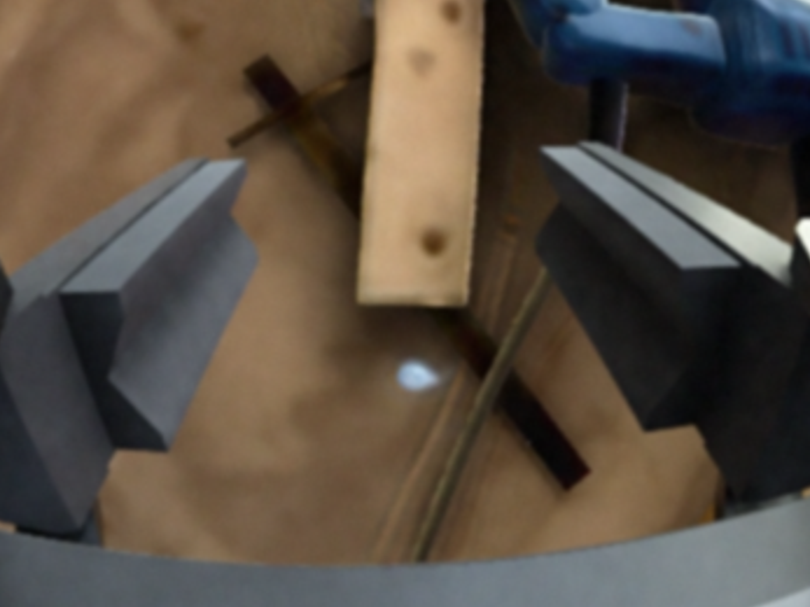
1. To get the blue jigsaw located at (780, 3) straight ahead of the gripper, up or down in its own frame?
up
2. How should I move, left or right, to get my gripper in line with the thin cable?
right
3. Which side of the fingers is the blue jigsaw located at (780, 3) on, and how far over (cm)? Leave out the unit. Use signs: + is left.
-12.5
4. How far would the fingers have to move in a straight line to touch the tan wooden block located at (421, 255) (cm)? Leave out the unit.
5.8
